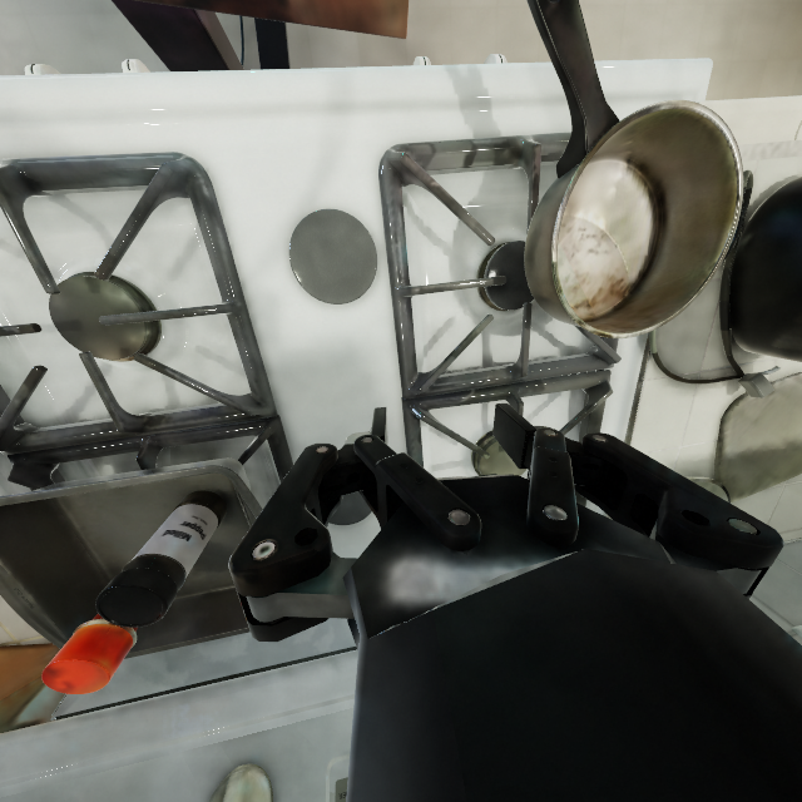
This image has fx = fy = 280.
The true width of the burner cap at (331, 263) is 8 cm.
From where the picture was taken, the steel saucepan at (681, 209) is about 25 cm away.
